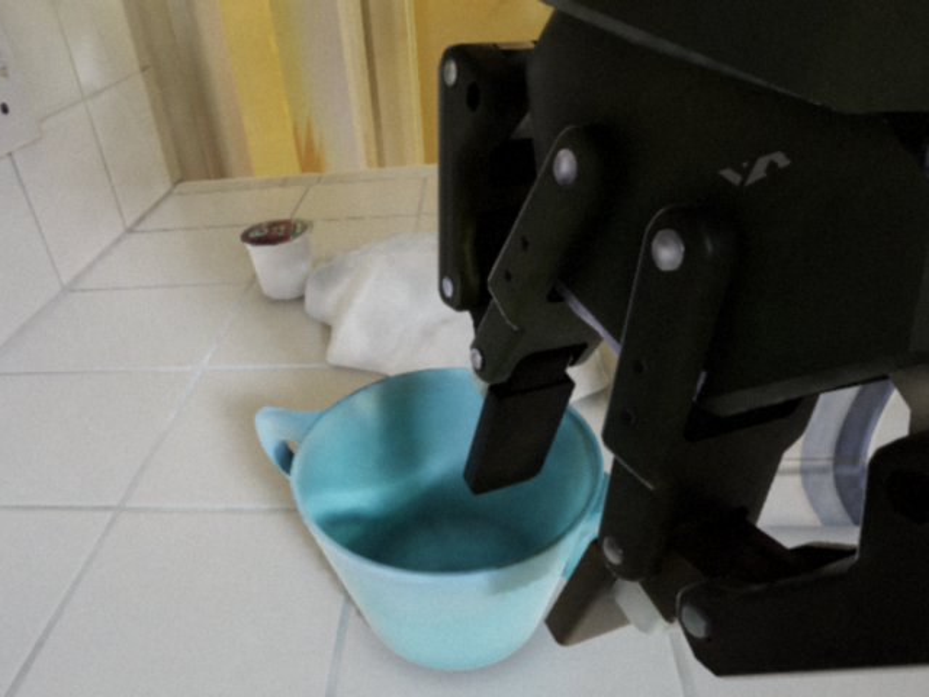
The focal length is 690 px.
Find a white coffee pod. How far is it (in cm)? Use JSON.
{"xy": [293, 259], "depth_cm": 45.2}
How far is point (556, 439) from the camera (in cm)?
23.8
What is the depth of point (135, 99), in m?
0.639
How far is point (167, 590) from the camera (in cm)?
27.0
